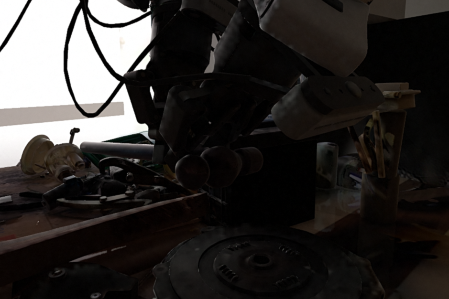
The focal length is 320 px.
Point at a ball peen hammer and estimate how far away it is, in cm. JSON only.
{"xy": [214, 173], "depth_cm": 31.1}
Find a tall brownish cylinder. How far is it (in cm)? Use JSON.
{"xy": [391, 113], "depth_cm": 53.7}
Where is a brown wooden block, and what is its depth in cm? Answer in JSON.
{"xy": [24, 258], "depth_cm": 38.3}
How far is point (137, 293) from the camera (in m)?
0.39
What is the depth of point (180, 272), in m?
0.37
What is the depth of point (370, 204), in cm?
58.8
